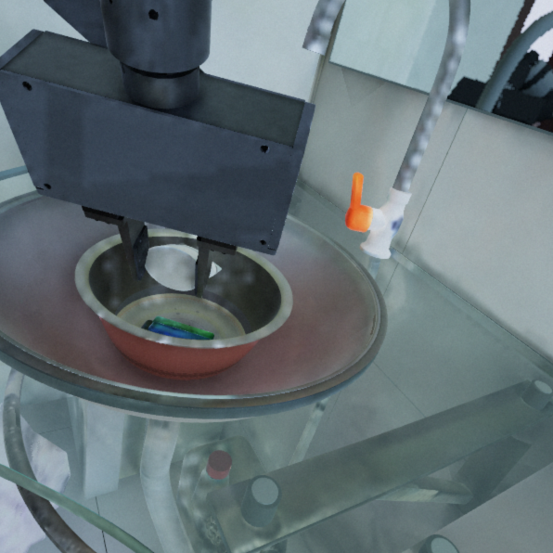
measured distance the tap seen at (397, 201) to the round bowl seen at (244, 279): 8.4 inches
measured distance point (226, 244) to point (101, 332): 10.2 inches
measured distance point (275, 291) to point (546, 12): 15.2 inches
